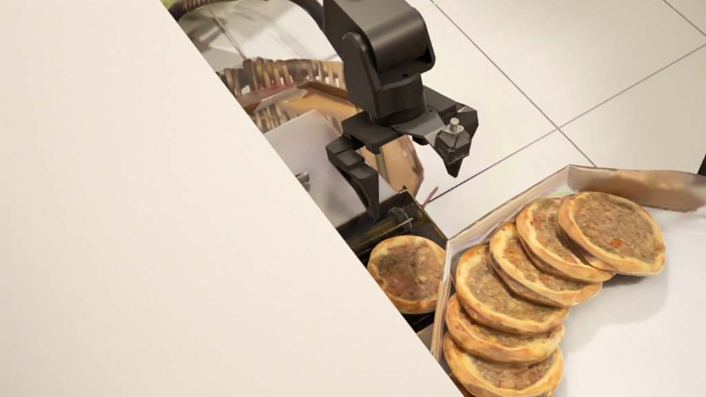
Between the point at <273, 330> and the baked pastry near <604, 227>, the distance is 53.9 cm.
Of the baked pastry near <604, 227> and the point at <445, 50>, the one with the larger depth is the point at <445, 50>.
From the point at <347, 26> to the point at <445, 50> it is 162.8 cm.
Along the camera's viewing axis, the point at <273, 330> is 41.8 cm out.
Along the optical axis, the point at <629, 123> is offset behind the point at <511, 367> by 156.0 cm.
